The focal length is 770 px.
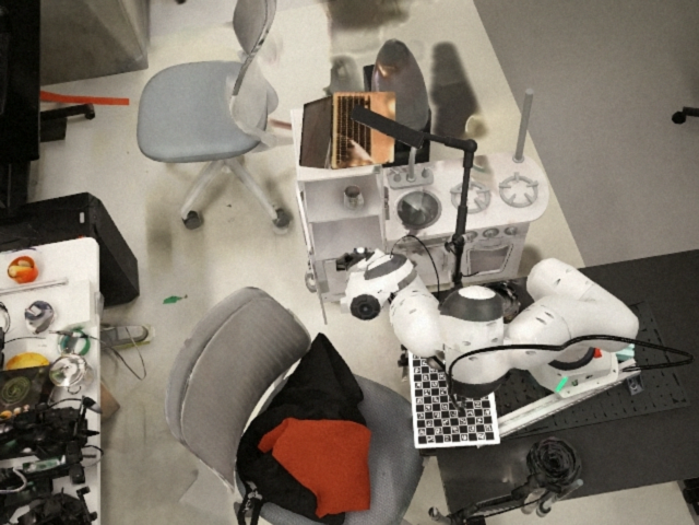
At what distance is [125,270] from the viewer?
2903 millimetres

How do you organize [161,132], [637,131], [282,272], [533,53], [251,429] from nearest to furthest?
[251,429]
[161,132]
[282,272]
[637,131]
[533,53]

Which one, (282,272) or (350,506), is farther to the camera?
(282,272)

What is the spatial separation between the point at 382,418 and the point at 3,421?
3.480 ft

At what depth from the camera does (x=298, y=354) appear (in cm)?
222.0

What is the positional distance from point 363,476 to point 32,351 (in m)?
1.040

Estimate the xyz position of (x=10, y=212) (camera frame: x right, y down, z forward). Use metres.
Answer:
(-1.193, -0.175, 2.724)

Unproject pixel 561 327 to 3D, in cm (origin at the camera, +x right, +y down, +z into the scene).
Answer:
(40.4, 12.4, 147.3)

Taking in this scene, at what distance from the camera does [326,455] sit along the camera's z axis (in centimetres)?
205.3

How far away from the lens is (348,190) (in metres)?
2.487

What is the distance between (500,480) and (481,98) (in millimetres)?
2061

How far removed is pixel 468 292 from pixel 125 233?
216.2 cm

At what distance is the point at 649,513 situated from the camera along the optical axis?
8.410 feet

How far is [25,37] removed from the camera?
2878 mm

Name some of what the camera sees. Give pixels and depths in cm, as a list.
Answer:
- red cloth (343, 465): 206.1 cm
- office chair (168, 128): 288.4 cm
- grey chair (269, 340): 207.2 cm

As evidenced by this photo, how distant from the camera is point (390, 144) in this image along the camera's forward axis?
2.330 meters

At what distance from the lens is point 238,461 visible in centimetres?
214.4

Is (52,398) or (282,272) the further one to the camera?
(282,272)
